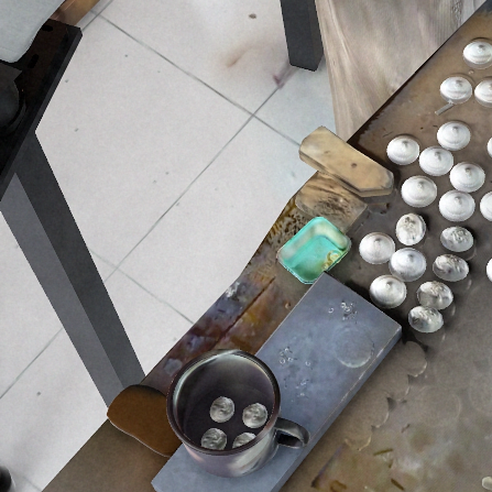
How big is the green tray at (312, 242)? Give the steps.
Physical span ~ 5.1 cm
Edges: (291, 272), (336, 227)
Span in the image = sqrt((336 - 291)**2 + (272 - 227)**2) = 64 px
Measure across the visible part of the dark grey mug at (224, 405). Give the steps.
Physical span ~ 9.7 cm
Edges: (195, 356), (262, 466)
Span in the image = sqrt((262 - 195)**2 + (466 - 356)**2) = 129 px
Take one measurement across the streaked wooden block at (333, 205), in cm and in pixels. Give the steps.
Physical span ~ 5.4 cm
Edges: (304, 186), (357, 220)
Span in the image = sqrt((357 - 304)**2 + (220 - 186)**2) = 63 px
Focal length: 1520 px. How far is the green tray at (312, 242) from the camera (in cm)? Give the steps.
Depth = focal length * physical span / span in the image = 1520 * 5.1 / 64 = 121.1 cm
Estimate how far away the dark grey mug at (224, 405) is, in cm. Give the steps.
Depth = focal length * physical span / span in the image = 1520 * 9.7 / 129 = 114.3 cm
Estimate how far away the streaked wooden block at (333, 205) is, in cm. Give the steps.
Depth = focal length * physical span / span in the image = 1520 * 5.4 / 63 = 130.3 cm
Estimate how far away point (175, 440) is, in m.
1.148
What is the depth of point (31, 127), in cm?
128.4
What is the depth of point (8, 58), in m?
1.151
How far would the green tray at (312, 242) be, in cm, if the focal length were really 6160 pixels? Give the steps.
Depth = focal length * physical span / span in the image = 6160 * 5.1 / 64 = 490.9 cm
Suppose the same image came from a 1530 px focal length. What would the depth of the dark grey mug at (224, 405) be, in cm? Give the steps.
Depth = focal length * physical span / span in the image = 1530 * 9.7 / 129 = 115.0 cm
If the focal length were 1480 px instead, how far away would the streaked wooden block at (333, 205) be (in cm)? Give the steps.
Depth = focal length * physical span / span in the image = 1480 * 5.4 / 63 = 126.9 cm
